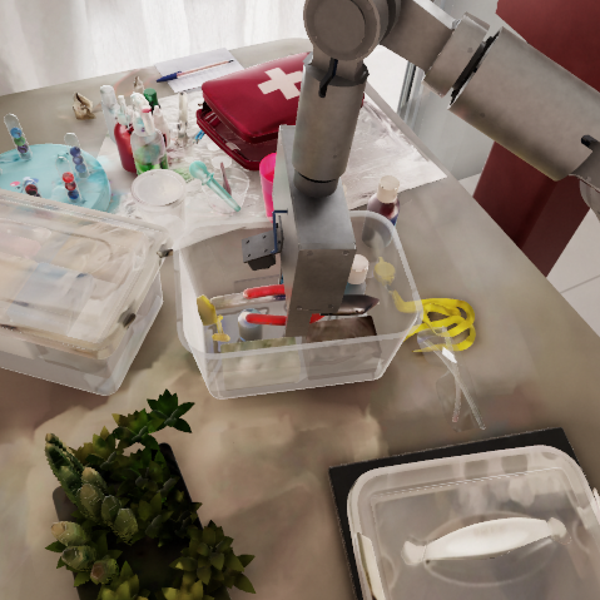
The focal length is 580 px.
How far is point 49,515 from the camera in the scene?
0.574 metres

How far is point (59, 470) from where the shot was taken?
0.486m

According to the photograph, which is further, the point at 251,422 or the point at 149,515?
the point at 251,422

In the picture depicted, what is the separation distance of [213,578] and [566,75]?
1.505 ft

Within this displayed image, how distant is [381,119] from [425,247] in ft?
0.930

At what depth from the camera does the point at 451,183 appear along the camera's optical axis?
35.09 inches

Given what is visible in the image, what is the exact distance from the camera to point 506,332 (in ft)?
2.398

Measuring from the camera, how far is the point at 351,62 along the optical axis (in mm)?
372

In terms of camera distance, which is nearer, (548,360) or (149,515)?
(149,515)

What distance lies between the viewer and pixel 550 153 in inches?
14.65

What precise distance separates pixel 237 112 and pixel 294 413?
432 millimetres

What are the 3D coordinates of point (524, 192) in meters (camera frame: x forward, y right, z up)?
(0.864, 0.337, 0.162)

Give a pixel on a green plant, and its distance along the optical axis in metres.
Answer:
[133, 520], 0.479 metres

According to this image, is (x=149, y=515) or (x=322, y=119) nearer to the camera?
(x=322, y=119)

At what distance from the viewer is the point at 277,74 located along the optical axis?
86.5 cm

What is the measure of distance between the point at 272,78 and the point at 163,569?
664 millimetres

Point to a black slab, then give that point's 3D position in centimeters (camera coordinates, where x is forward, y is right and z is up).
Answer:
[338, 474], at (59.2, 4.0, -17.8)

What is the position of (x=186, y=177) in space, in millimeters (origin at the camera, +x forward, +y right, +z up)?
(865, -167, 181)

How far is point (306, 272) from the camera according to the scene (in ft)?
1.461
